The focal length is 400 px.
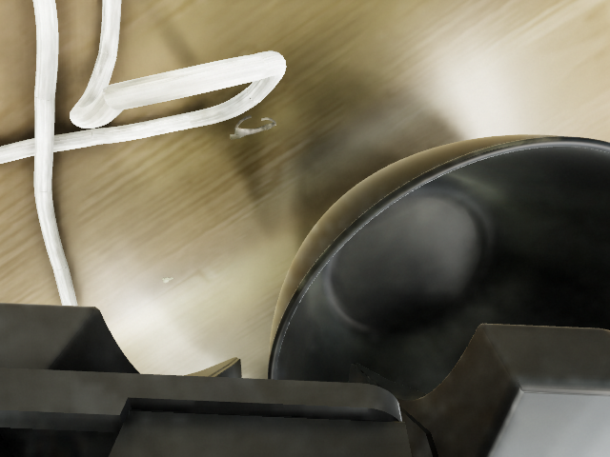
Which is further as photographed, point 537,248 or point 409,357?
point 409,357

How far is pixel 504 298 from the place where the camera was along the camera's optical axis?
22.6 cm

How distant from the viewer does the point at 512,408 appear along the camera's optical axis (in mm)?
48

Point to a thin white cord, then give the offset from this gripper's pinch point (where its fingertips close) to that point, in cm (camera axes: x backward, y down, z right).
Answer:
(89,109), offset (6.0, -8.7, -5.1)

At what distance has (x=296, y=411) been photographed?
42mm

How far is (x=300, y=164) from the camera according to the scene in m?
0.184

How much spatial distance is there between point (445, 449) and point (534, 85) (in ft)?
0.598

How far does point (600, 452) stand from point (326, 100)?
0.151 metres

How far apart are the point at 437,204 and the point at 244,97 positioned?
0.383 feet

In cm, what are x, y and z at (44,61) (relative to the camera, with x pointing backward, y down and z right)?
(-13.4, -5.6, -8.8)

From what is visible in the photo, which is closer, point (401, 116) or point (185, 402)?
point (185, 402)

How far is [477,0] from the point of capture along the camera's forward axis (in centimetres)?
16.7

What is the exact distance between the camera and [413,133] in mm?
188

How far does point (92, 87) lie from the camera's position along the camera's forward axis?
14.0 cm

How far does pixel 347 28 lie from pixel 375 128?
44mm

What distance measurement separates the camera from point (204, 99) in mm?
164

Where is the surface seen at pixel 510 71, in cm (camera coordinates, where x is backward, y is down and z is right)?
(-18.3, -7.2, 9.4)

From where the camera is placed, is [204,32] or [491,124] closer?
[204,32]
